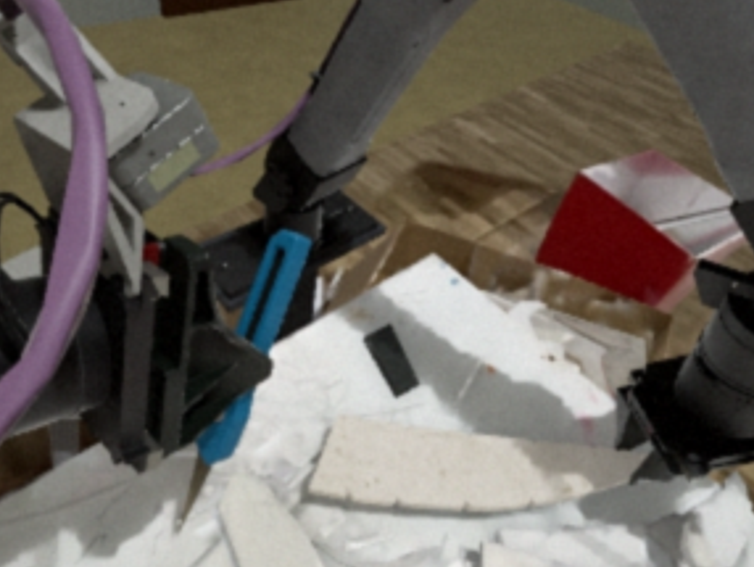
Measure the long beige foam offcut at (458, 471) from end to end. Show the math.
True size ~ 22.6 cm
Edges: (321, 454), (603, 490)
Size in the image = sqrt((603 - 321)**2 + (490 - 454)**2) = 284 px
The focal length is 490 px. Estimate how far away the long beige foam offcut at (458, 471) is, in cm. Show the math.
Depth = focal length * true size / size in the image = 490 * 22.6 / 284 = 39.0 cm
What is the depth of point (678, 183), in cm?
121.1
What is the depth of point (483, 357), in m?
0.500
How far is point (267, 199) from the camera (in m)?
0.485
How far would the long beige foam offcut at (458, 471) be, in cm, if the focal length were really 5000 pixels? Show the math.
Depth = focal length * true size / size in the image = 5000 * 22.6 / 284 = 397.9 cm
